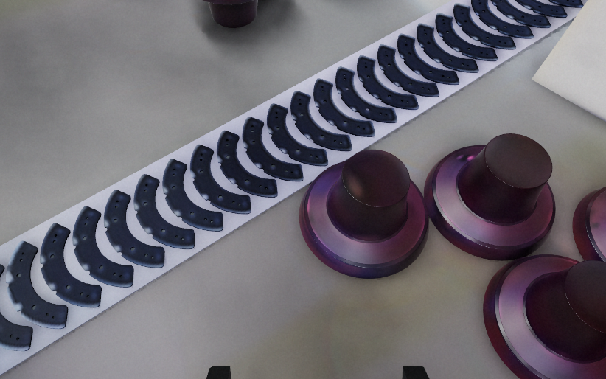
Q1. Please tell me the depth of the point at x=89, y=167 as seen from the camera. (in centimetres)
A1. Somewhere near 31.3 cm.

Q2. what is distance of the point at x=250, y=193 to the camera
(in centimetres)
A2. The depth is 30.4 cm.

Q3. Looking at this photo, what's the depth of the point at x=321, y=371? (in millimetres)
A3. About 255 mm.

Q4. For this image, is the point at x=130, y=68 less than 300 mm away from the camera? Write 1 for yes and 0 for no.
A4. 0

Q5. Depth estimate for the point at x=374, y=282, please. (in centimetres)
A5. Around 28.1 cm.

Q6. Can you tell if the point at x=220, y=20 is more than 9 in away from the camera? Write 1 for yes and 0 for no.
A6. 1

